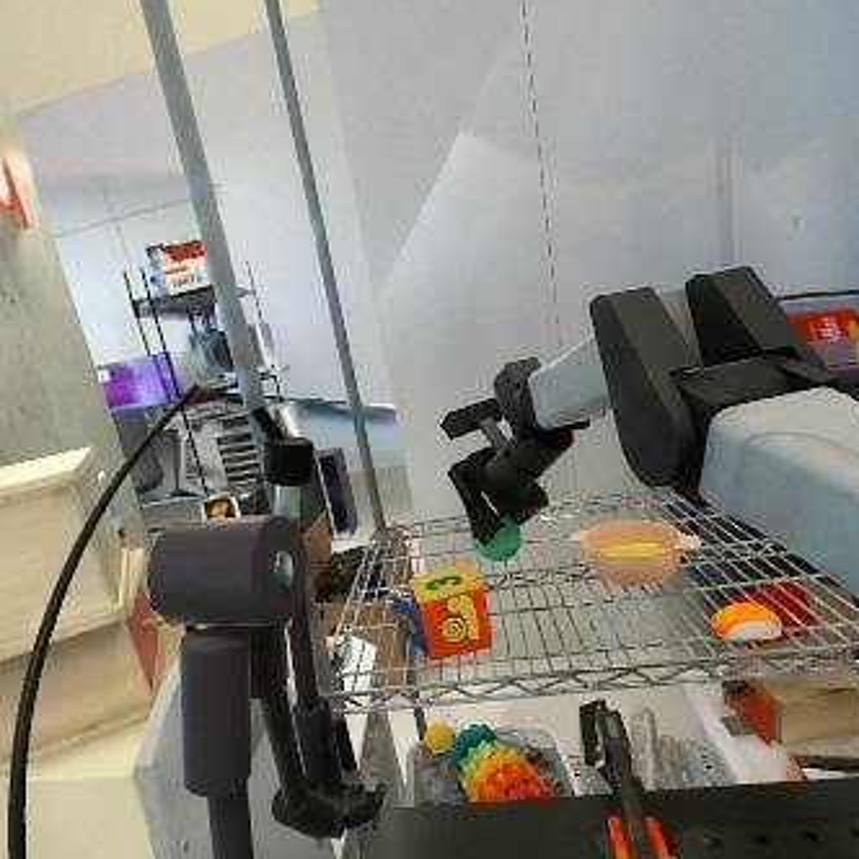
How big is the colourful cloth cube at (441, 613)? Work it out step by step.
True size ≈ 10.1 cm
Endpoints: (431, 572), (452, 656)
Apparent size = √((452 − 431)² + (656 − 572)²) = 87 px
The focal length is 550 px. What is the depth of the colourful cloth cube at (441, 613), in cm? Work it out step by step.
Depth = focal length × true size ÷ apparent size = 550 × 10.1 ÷ 87 = 63.9 cm
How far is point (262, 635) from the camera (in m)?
0.197
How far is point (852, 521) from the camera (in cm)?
21.7
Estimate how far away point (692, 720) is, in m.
1.424
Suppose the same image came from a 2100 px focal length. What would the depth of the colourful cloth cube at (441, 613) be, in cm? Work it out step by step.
Depth = focal length × true size ÷ apparent size = 2100 × 10.1 ÷ 87 = 243.8 cm
